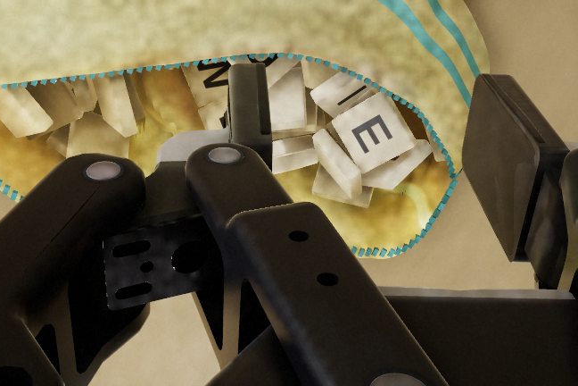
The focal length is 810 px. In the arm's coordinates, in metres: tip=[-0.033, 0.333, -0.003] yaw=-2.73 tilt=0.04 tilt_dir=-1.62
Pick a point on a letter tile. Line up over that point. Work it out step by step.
Letter tile: pixel (346, 179)
Going straight down, the gripper lands at: (328, 26)
Offset right in the image ~ 0.009 m
Offset up in the image ~ -0.049 m
Image right, in the arm's axes = (cos(yaw), sin(yaw)) = (cos(-2.73), sin(-2.73)) = (-0.916, -0.400)
Image up, in the arm's axes = (-sin(yaw), cos(yaw)) = (0.400, -0.916)
Move = offset right * image right + offset up * image up = 0.009 * (-0.916, -0.400) + (-0.049) * (0.400, -0.916) = (-0.028, 0.041) m
New position = tip + move = (-0.033, 0.333) + (-0.028, 0.041) = (-0.061, 0.374) m
Distance to move = sqrt((-0.028)**2 + 0.041**2) = 0.050 m
Lined up to begin with (within 0.02 m)? 0.050 >= 0.02, so no
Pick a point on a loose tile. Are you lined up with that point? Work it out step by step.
Loose tile: pixel (292, 164)
Going straight down, the gripper lands at: (328, 26)
Offset right in the image ~ -0.007 m
Offset up in the image ~ -0.048 m
Image right, in the arm's axes = (cos(yaw), sin(yaw)) = (cos(-2.73), sin(-2.73)) = (-0.916, -0.400)
Image up, in the arm's axes = (-sin(yaw), cos(yaw)) = (0.400, -0.916)
Move = offset right * image right + offset up * image up = -0.007 * (-0.916, -0.400) + (-0.048) * (0.400, -0.916) = (-0.013, 0.047) m
New position = tip + move = (-0.033, 0.333) + (-0.013, 0.047) = (-0.046, 0.380) m
Distance to move = sqrt((-0.013)**2 + 0.047**2) = 0.049 m
Lined up (within 0.02 m)? 0.049 >= 0.02, so no
